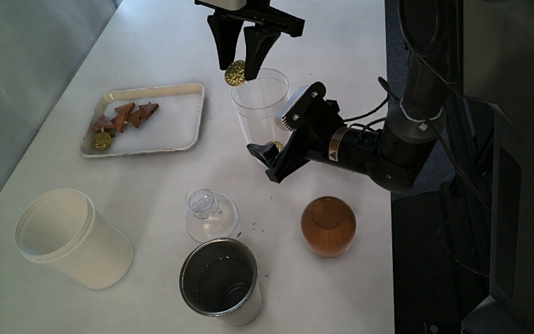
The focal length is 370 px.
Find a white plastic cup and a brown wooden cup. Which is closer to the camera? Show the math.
White plastic cup: at (60, 228), depth ≈ 54.6 cm
Brown wooden cup: at (331, 221), depth ≈ 48.4 cm
Compare the depths: 48.4 < 54.6
Closer: brown wooden cup
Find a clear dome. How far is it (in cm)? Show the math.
Location: (199, 226)
Edges: (184, 216), (239, 216)
Size in the image = 239 - 184 = 55 px
True size ≈ 8.2 cm
Depth = focal length × true size / size in the image = 370 × 8.2 / 55 = 55.2 cm
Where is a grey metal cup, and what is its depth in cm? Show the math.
Location: (219, 269)
Edges: (213, 238), (224, 322)
Size in the image = √((224 - 213)² + (322 - 238)²) = 85 px
True size ≈ 10.3 cm
Depth = focal length × true size / size in the image = 370 × 10.3 / 85 = 44.8 cm
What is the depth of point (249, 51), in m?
0.476
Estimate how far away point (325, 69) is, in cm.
76.6
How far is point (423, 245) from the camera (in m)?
1.088
